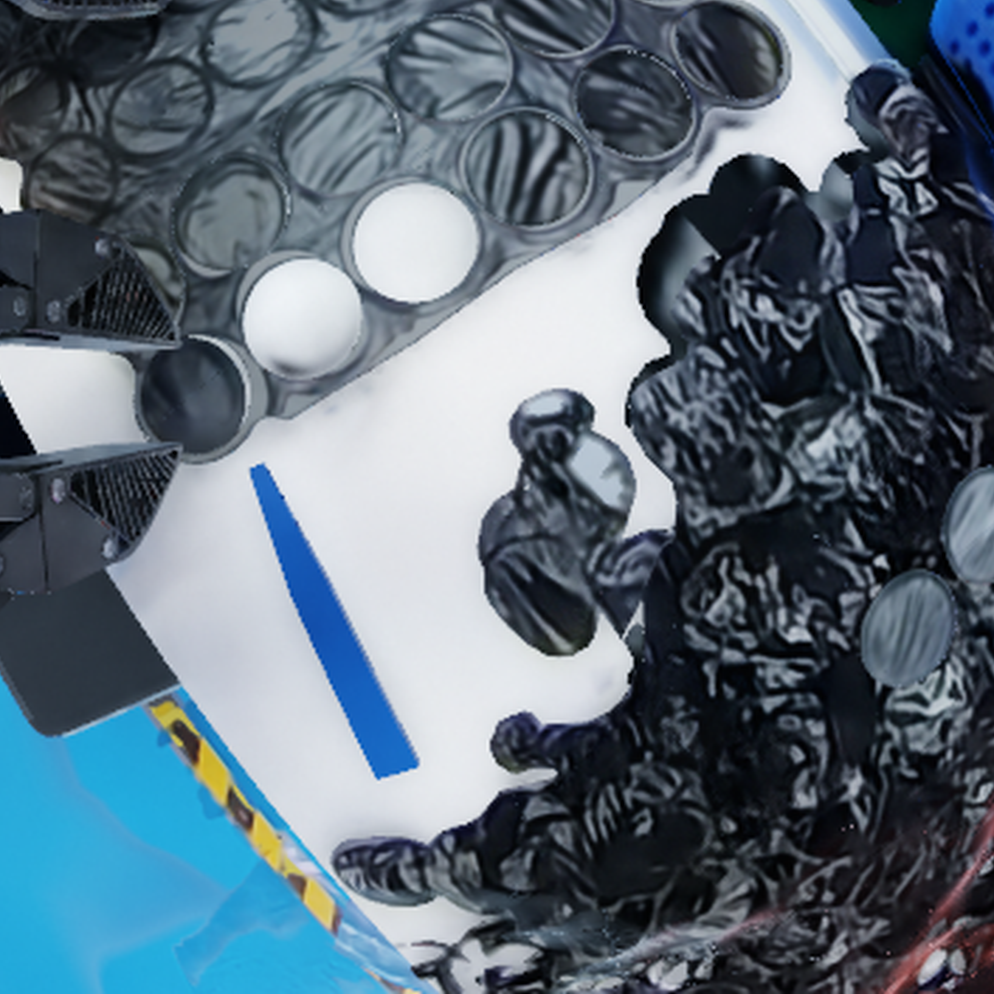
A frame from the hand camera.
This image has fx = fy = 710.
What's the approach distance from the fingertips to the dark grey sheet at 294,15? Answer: The dark grey sheet is 2.7 centimeters ahead.
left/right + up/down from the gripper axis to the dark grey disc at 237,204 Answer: The gripper should go 1.9 centimeters right and 6.6 centimeters up.
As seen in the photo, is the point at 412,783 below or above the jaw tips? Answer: The point at 412,783 appears below the jaw tips in the photo.
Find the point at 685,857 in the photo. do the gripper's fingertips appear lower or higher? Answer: The gripper's fingertips are higher in the photo.
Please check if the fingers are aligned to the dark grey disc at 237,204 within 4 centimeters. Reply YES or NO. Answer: NO
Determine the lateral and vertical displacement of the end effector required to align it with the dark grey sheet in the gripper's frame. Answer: Approximately 3.5 centimeters right and 13.3 centimeters up.
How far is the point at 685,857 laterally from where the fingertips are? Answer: Best guess: 16.7 centimeters right.
